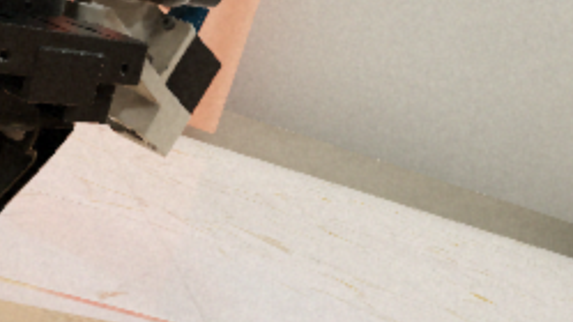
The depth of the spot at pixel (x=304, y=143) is 193 centimetres.
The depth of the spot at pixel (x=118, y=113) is 30 centimetres.
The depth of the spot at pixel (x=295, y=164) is 193 centimetres.
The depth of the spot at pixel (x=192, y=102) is 32 centimetres.
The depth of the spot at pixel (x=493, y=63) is 204 centimetres.
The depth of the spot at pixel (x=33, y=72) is 20 centimetres.
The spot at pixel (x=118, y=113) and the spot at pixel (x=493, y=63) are 184 centimetres apart.
